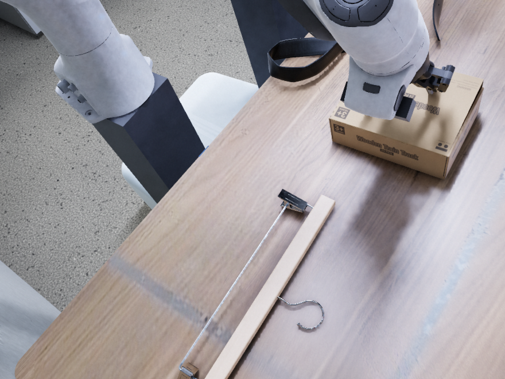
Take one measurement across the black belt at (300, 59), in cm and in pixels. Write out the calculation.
Physical size ~ 13.4 cm
Edge pixels: (268, 62), (338, 56)
Size in pixels = sqrt((338 - 268)**2 + (62 - 56)**2) = 70 px
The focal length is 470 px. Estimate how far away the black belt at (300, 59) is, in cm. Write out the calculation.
Depth = focal length * physical size / size in pixels = 470 * 13.4 / 70 = 90.0 cm
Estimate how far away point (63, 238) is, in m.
1.875
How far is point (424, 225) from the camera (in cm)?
69.9
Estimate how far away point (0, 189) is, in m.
2.066
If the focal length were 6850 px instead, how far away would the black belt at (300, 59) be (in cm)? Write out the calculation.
Depth = focal length * physical size / size in pixels = 6850 * 13.4 / 70 = 1311.3 cm
